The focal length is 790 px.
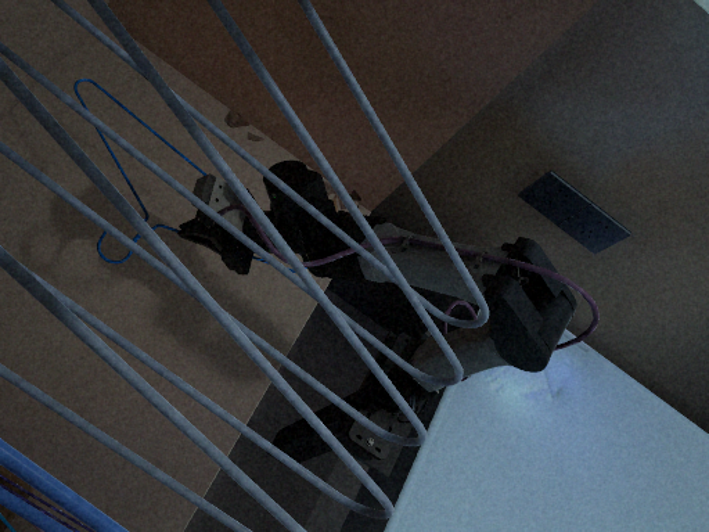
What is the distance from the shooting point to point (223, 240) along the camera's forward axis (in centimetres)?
103.6

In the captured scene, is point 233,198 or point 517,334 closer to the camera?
point 517,334

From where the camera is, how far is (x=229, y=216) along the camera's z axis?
1005mm

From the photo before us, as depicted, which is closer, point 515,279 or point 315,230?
point 515,279

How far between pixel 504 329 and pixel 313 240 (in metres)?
0.268

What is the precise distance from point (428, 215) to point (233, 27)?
0.325 ft

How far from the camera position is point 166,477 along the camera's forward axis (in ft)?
0.800

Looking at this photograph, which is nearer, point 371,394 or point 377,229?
point 377,229

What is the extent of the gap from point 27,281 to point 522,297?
0.736 m

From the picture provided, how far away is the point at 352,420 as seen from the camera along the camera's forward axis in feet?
3.958

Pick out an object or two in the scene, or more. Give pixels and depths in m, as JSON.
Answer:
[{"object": "grey hanger", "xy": [421, 438], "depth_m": 0.274}, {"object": "blue hanger", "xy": [42, 485], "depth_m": 0.163}]

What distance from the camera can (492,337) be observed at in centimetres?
91.4

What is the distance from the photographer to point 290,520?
0.708ft

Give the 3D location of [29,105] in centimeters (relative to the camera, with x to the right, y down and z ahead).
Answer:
(-6.6, -3.2, 16.0)

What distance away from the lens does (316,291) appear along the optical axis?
227 mm

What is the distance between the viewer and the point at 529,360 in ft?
2.902

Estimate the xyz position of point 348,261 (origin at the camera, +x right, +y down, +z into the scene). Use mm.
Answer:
(-8, -6, 965)

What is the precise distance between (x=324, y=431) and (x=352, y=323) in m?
0.070
